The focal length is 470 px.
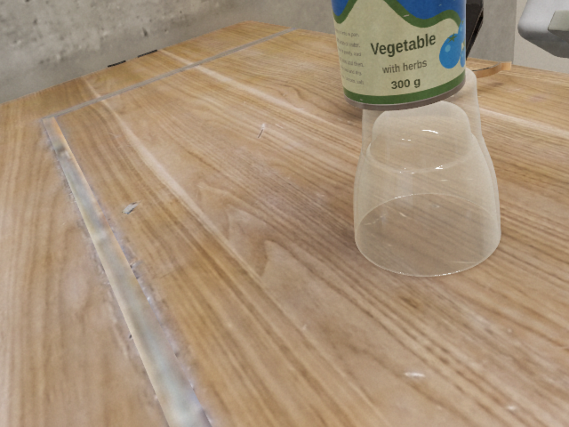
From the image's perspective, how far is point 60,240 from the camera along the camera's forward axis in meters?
0.413

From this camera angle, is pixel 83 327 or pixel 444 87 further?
pixel 83 327

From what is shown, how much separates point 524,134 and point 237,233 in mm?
254

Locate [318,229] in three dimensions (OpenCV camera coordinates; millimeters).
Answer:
(25, 12, 349)

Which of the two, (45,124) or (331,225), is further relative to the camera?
(45,124)

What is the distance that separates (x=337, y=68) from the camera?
2.148ft

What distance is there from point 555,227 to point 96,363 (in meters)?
0.295

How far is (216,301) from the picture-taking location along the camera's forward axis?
306 mm

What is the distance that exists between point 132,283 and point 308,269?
12.9cm

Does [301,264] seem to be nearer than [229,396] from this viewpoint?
No

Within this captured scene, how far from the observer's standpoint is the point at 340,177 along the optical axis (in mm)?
406

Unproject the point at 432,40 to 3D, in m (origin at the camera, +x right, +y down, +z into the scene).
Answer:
(0.068, -0.080, 0.220)

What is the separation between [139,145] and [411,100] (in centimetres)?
40.9

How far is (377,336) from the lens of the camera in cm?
25.8

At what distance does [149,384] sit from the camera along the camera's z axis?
10.23 inches

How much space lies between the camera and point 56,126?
0.700m

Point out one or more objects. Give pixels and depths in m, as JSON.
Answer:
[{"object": "clear cup", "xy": [424, 210], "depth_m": 0.267}]

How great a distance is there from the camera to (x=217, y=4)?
103.9cm
